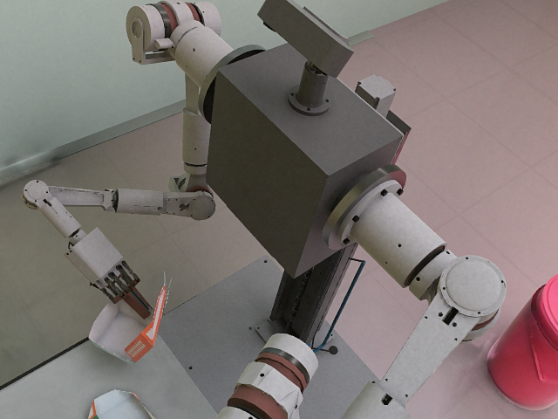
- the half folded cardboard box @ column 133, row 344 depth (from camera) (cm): 110.8
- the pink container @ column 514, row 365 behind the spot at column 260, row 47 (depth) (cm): 108.5
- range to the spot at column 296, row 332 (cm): 178.2
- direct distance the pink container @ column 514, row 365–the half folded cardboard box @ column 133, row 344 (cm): 153.4
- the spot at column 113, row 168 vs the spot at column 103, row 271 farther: spot at column 113, row 168
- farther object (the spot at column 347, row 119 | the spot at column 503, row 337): spot at column 503, row 337
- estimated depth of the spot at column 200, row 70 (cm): 107.7
